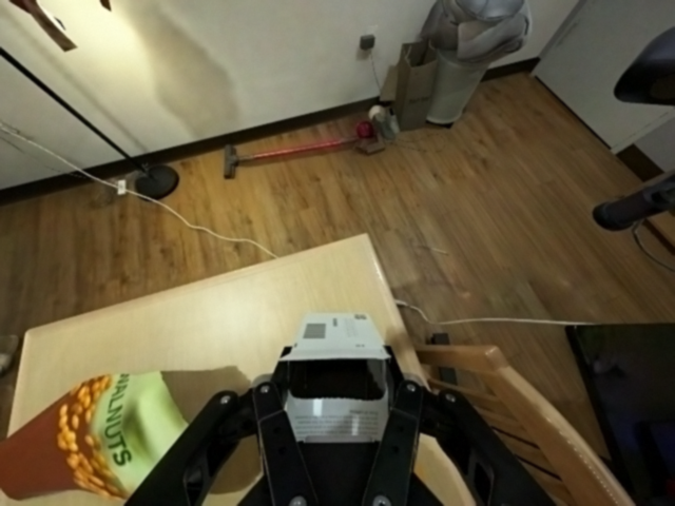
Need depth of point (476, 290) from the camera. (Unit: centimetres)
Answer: 121.5 cm.
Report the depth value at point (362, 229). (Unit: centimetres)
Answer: 134.2 cm.
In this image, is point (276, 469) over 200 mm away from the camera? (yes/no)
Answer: No.
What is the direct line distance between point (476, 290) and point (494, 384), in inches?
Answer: 40.8 in.
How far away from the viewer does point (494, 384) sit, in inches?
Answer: 13.4 in.
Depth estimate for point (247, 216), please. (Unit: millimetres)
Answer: 1366 mm.
